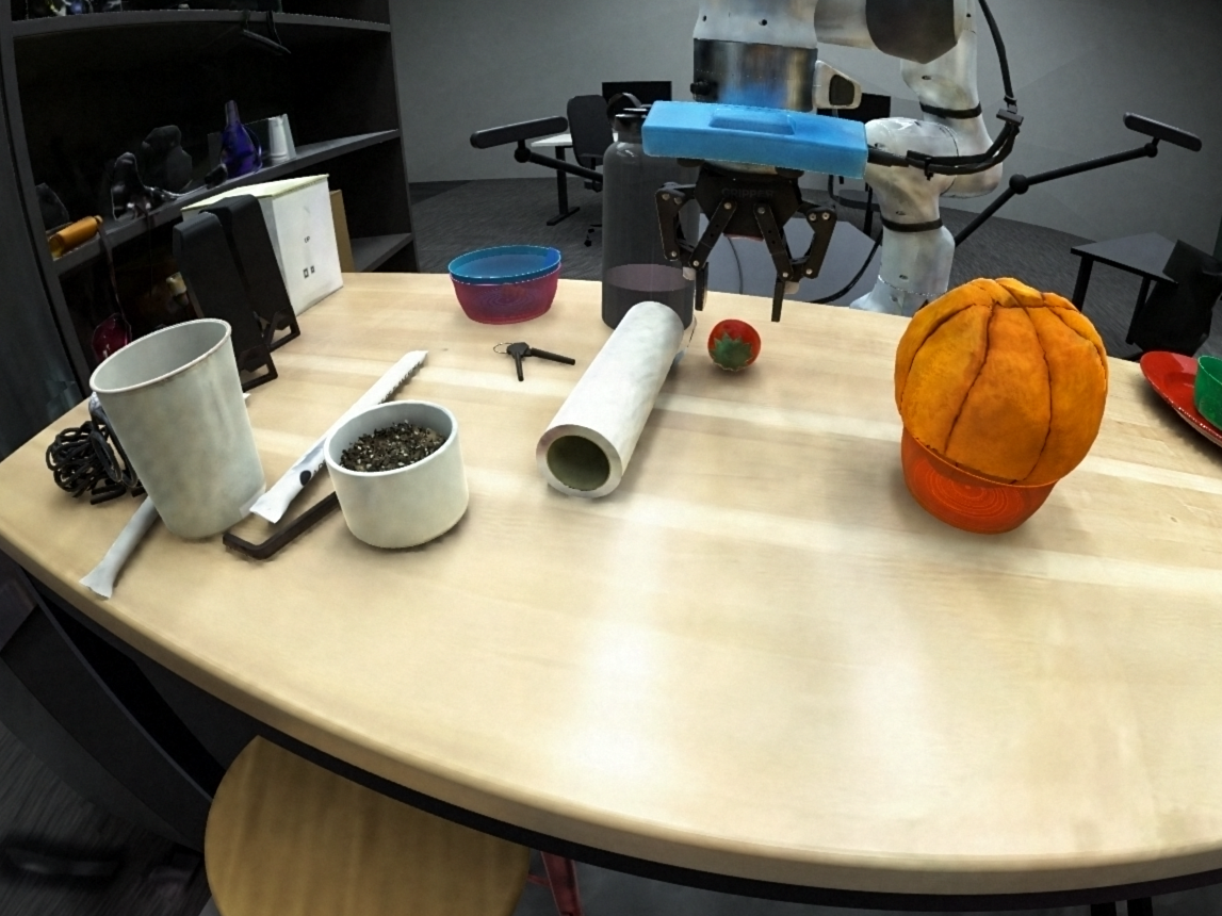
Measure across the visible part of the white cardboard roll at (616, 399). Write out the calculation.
Physical span ≈ 5.1 cm
Edges: (579, 381), (648, 416)
Span in pixels = √((648 − 579)² + (416 − 381)²) = 77 px
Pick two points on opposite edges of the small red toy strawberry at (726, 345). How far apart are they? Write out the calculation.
Physical span ≈ 4.5 cm
Edges: (707, 345), (760, 345)
Span in pixels = 760 − 707 = 53 px
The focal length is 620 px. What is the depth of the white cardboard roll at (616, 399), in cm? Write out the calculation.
Distance from the camera = focal length × physical span / span in pixels = 620 × 5.1 / 77 = 41.1 cm
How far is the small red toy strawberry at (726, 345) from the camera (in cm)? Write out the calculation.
Distance from the camera = focal length × physical span / span in pixels = 620 × 4.5 / 53 = 52.6 cm
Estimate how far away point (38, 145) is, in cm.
80.8
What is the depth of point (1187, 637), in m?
0.242
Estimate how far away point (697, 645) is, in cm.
28.0
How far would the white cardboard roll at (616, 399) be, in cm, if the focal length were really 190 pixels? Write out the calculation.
Distance from the camera = focal length × physical span / span in pixels = 190 × 5.1 / 77 = 12.6 cm
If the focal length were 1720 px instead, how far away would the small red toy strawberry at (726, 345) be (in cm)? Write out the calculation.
Distance from the camera = focal length × physical span / span in pixels = 1720 × 4.5 / 53 = 146.0 cm
